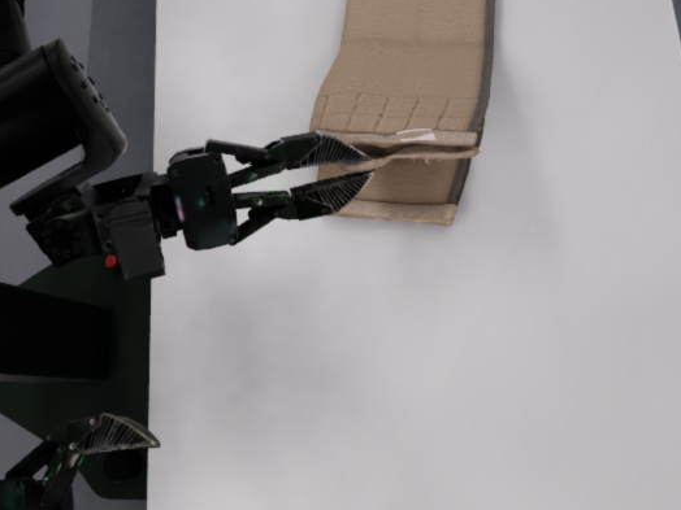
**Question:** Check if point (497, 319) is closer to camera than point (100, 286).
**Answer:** Yes

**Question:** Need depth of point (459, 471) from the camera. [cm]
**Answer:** Close to 59.3 cm.

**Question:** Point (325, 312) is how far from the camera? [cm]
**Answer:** It's 66.7 cm away.

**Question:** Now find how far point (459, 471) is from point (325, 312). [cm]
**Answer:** ~20.9 cm

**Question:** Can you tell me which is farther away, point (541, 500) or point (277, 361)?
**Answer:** Farther: point (277, 361)

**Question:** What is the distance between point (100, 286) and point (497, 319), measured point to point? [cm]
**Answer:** Best guess: 95.2 cm.

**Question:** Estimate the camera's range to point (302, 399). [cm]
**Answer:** Estimated at 65.2 cm.

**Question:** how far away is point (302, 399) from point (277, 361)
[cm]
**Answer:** They're about 4.9 cm apart.

